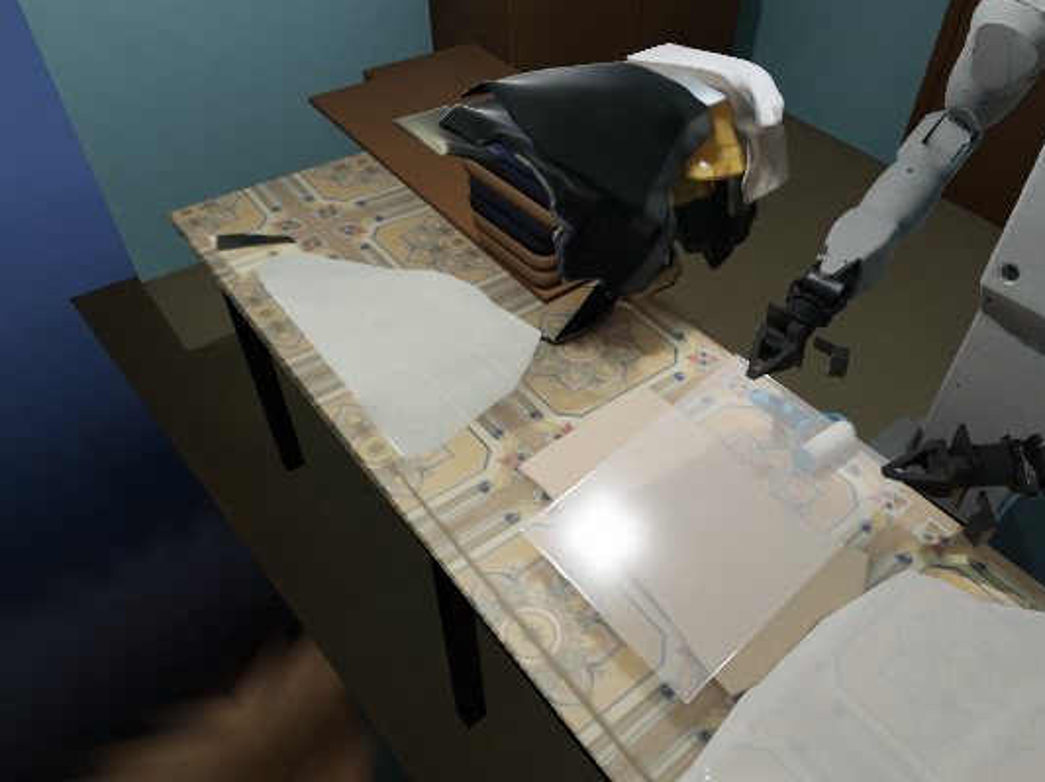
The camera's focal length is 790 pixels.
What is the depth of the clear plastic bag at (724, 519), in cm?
104.9
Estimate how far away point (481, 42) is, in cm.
253.2
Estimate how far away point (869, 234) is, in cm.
123.9
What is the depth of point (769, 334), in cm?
115.5
